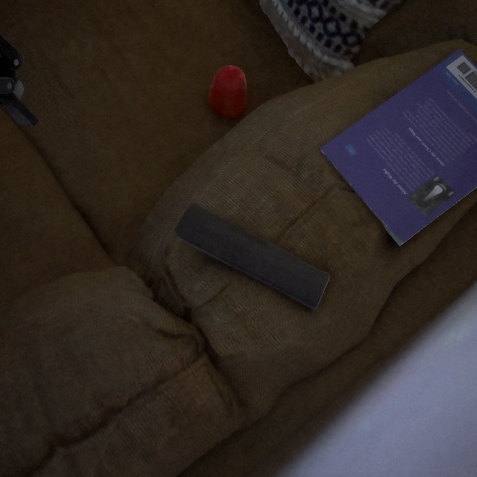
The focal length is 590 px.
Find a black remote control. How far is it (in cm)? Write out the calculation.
Pixel: (247, 251)
Edge pixels: (181, 218), (323, 292)
Size in pixels = √((323 − 181)² + (292 − 218)²) = 160 px
True size ≈ 17.8 cm
Distance from the camera = focal length × true size ÷ size in pixels = 590 × 17.8 ÷ 160 = 65.6 cm
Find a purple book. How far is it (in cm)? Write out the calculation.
Pixel: (410, 139)
Edge pixels: (390, 97), (465, 195)
Size in pixels = √((465 − 390)² + (195 − 97)²) = 123 px
True size ≈ 15.3 cm
Distance from the camera = focal length × true size ÷ size in pixels = 590 × 15.3 ÷ 123 = 73.4 cm
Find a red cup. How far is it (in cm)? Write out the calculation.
Pixel: (221, 90)
Edge pixels: (227, 65), (227, 118)
Size in pixels = 118 − 65 = 53 px
True size ≈ 10.3 cm
Distance from the camera = focal length × true size ÷ size in pixels = 590 × 10.3 ÷ 53 = 114.7 cm
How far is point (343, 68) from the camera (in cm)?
109.9
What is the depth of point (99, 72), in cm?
112.7
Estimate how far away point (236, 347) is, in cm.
63.1
